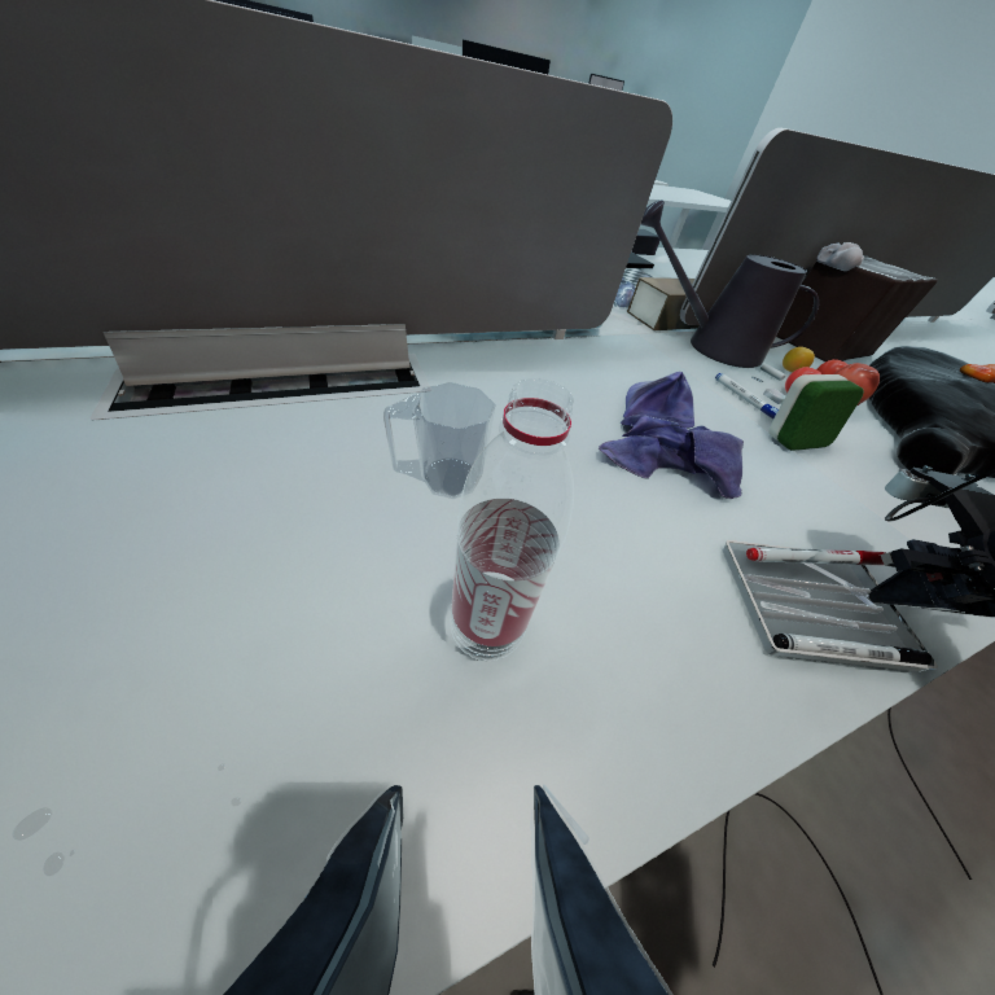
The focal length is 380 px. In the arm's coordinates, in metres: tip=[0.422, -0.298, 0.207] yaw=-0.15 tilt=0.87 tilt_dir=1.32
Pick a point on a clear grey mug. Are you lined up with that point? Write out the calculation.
Clear grey mug: at (443, 434)
Spot straight below the gripper: (446, 840)
Error right in the picture ≈ -0.030 m
Error up in the picture ≈ 0.274 m
Picture right, in the arm's axes = (cos(yaw), sin(yaw)) = (cos(-0.15), sin(-0.15)) = (0.989, -0.149)
Picture up, in the arm's axes = (-sin(yaw), cos(yaw)) = (0.149, 0.989)
Move = error right * picture right + error up * picture up = -0.030 * (0.989, -0.149) + 0.274 * (0.149, 0.989) = (0.011, 0.275) m
Target = tip + move = (0.422, -0.298) + (0.011, 0.275) = (0.433, -0.023) m
Length of the move = sqrt(0.011^2 + 0.275^2) = 0.275 m
Lined up (within 0.02 m)? 0.275 >= 0.02, so no
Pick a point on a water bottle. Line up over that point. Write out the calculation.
Water bottle: at (494, 556)
Spot straight below the gripper: (446, 840)
Error right in the picture ≈ 0.011 m
Error up in the picture ≈ 0.106 m
Picture right, in the arm's axes = (cos(yaw), sin(yaw)) = (cos(-0.15), sin(-0.15)) = (0.989, -0.149)
Picture up, in the arm's axes = (-sin(yaw), cos(yaw)) = (0.149, 0.989)
Move = error right * picture right + error up * picture up = 0.011 * (0.989, -0.149) + 0.106 * (0.149, 0.989) = (0.027, 0.103) m
Target = tip + move = (0.422, -0.298) + (0.027, 0.103) = (0.449, -0.195) m
Length of the move = sqrt(0.027^2 + 0.103^2) = 0.106 m
Already lined up (within 0.02 m)? 0.106 >= 0.02, so no
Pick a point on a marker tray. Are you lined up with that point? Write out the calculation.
Marker tray: at (796, 609)
Spot straight below the gripper: (446, 840)
Error right in the picture ≈ 0.328 m
Error up in the picture ≈ 0.169 m
Picture right, in the arm's axes = (cos(yaw), sin(yaw)) = (cos(-0.15), sin(-0.15)) = (0.989, -0.149)
Picture up, in the arm's axes = (-sin(yaw), cos(yaw)) = (0.149, 0.989)
Move = error right * picture right + error up * picture up = 0.328 * (0.989, -0.149) + 0.169 * (0.149, 0.989) = (0.350, 0.118) m
Target = tip + move = (0.422, -0.298) + (0.350, 0.118) = (0.772, -0.180) m
Length of the move = sqrt(0.350^2 + 0.118^2) = 0.369 m
Lined up (within 0.02 m)? 0.369 >= 0.02, so no
